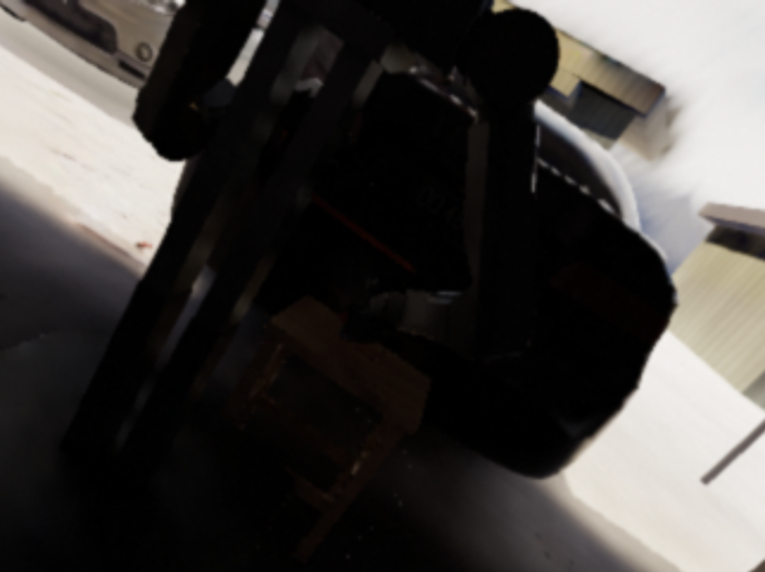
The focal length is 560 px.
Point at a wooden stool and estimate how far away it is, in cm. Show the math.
Location: (369, 383)
Opposite edges: (246, 370), (372, 476)
Span in the image = √((372 − 246)² + (476 − 370)²) = 165 px
Actual span ≈ 37.8 cm
Distance from the camera = focal length × actual span / span in the image = 560 × 37.8 / 165 = 128.3 cm
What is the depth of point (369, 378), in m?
1.254
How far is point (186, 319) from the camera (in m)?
2.037
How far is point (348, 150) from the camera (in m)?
1.559
